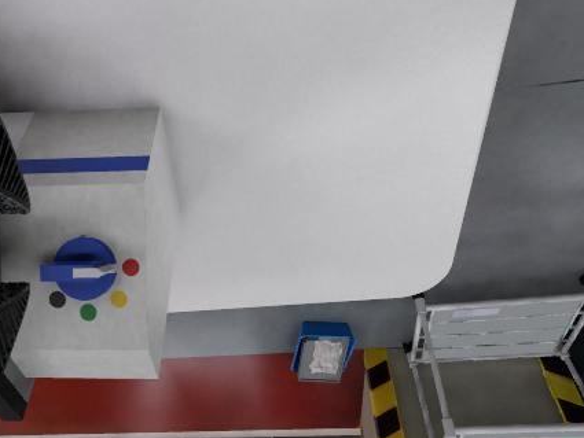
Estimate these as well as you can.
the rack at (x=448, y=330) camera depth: 187.9 cm.
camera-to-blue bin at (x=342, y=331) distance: 192.8 cm.
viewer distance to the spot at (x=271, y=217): 37.2 cm.
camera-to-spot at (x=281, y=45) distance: 27.8 cm.
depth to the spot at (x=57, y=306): 24.6 cm.
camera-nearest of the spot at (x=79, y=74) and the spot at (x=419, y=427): The spot at (x=79, y=74).
